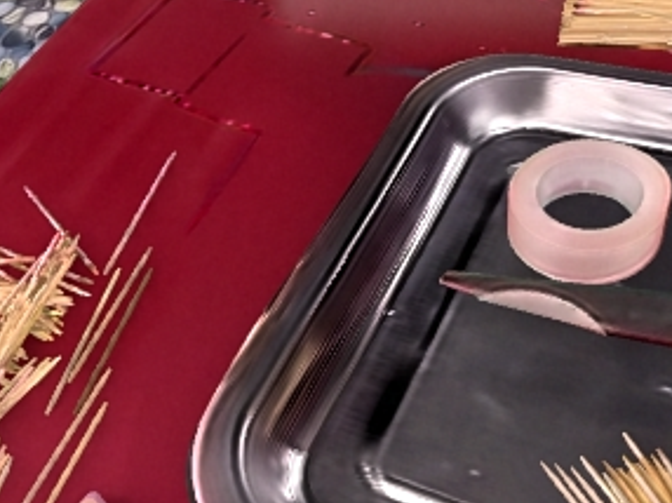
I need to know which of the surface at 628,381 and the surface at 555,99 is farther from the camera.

The surface at 555,99.

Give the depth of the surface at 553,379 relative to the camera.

9.1 in.

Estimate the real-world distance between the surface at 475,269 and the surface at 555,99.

3.0 in.

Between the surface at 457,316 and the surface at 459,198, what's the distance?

2.1 in.

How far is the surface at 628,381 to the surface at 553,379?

0.8 in.

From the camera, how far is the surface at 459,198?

11.4 in.

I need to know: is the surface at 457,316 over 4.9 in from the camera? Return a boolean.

True

